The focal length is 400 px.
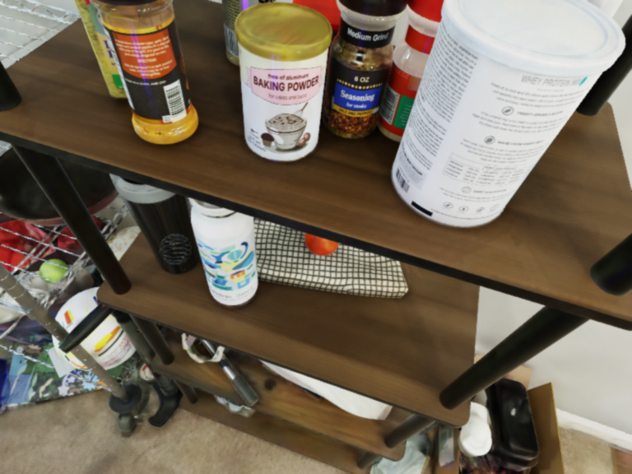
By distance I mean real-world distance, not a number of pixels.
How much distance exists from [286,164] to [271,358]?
1.159ft

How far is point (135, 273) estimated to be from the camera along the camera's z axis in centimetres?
66.0

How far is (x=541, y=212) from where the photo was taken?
33.7cm

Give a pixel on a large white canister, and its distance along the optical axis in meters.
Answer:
(458, 184), 0.284 meters

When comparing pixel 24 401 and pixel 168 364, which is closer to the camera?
pixel 168 364

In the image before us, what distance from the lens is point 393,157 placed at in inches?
14.25

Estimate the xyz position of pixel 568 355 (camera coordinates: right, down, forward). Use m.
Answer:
(0.643, 0.303, 1.016)

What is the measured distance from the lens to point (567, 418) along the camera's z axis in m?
1.244

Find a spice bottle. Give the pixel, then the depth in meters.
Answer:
(165, 81), 0.304 meters

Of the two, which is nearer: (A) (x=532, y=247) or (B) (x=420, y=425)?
(A) (x=532, y=247)

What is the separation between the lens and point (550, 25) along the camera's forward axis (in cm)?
23.2

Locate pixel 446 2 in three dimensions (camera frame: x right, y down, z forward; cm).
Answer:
(7.7, -13.7, 23.4)

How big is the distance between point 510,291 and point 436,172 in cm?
10.5

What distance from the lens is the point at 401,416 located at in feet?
2.928

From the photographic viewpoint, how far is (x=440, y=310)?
26.27 inches

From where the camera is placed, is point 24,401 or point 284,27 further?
point 24,401

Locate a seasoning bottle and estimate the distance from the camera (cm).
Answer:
(368, 52), 30.6 cm

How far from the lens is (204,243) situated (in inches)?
19.47

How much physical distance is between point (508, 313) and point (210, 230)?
795 millimetres

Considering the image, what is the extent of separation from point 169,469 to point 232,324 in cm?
75.6
